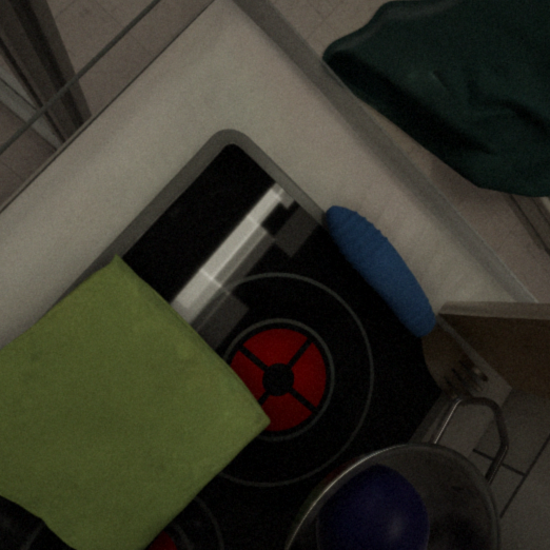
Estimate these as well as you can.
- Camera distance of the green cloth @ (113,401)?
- 16.4 cm
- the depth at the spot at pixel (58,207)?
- 17.7 cm
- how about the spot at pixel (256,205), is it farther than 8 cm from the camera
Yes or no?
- yes
